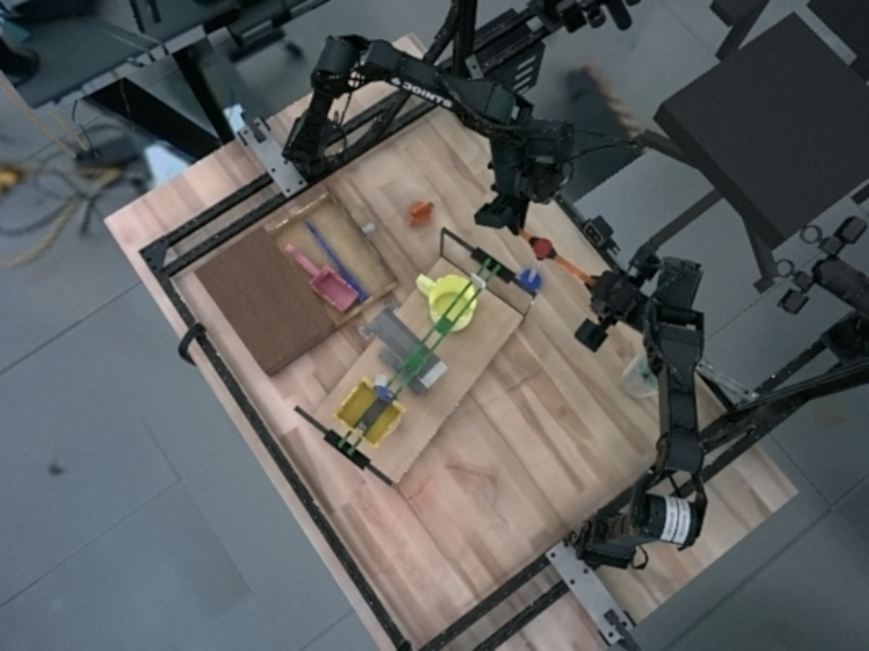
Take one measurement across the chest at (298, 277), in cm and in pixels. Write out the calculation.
Actual size ≈ 33.1 cm
Edge pixels: (230, 325), (373, 226)
Size in pixels = √((373 - 230)² + (325 - 226)²) = 174 px
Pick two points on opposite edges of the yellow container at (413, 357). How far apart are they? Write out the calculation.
Actual size ≈ 41.6 cm
Edge pixels: (340, 452), (492, 257)
Size in pixels = √((492 - 340)² + (452 - 257)²) = 247 px
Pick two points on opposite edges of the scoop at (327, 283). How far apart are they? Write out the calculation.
Actual size ≈ 16.4 cm
Edge pixels: (286, 247), (350, 303)
Size in pixels = √((350 - 286)² + (303 - 247)²) = 85 px
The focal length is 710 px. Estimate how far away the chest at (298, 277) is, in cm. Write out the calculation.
Distance = focal length × actual size / size in pixels = 710 × 33.1 / 174 = 135.1 cm
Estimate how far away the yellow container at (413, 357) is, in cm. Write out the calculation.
Distance = focal length × actual size / size in pixels = 710 × 41.6 / 247 = 119.6 cm
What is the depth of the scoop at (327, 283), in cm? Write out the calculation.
Distance = focal length × actual size / size in pixels = 710 × 16.4 / 85 = 137.0 cm
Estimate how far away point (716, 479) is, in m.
1.32
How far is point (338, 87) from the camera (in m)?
1.08
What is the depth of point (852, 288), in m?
1.18
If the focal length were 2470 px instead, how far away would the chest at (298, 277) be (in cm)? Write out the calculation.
Distance = focal length × actual size / size in pixels = 2470 × 33.1 / 174 = 469.9 cm
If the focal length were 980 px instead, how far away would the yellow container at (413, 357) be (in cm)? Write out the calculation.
Distance = focal length × actual size / size in pixels = 980 × 41.6 / 247 = 165.1 cm
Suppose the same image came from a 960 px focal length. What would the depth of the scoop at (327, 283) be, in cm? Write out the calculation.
Distance = focal length × actual size / size in pixels = 960 × 16.4 / 85 = 185.2 cm
